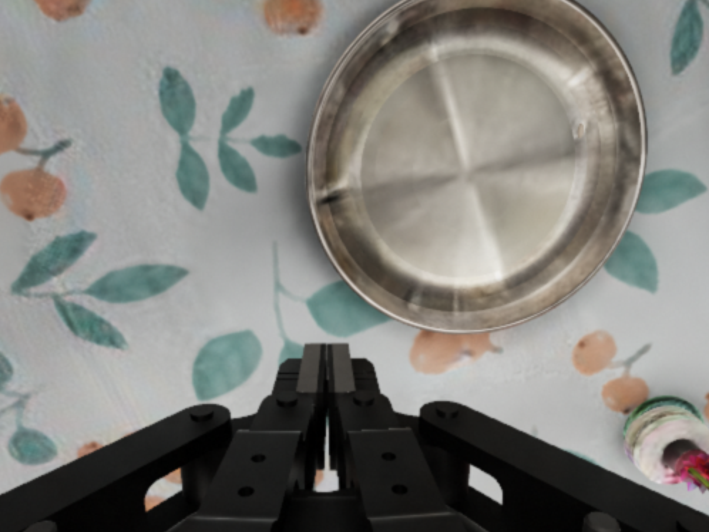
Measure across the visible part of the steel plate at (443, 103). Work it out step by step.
Actual size ≈ 13.8 cm
Edge pixels: (305, 155), (647, 155)
Size in pixels = 647 - 305 = 342 px
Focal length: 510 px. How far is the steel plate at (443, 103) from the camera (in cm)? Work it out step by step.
Depth = focal length * actual size / size in pixels = 510 * 13.8 / 342 = 20.6 cm
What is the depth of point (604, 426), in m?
0.260
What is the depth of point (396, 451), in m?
0.089
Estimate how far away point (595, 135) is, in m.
0.214
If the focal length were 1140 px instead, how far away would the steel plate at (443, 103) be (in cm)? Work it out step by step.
Depth = focal length * actual size / size in pixels = 1140 * 13.8 / 342 = 46.0 cm
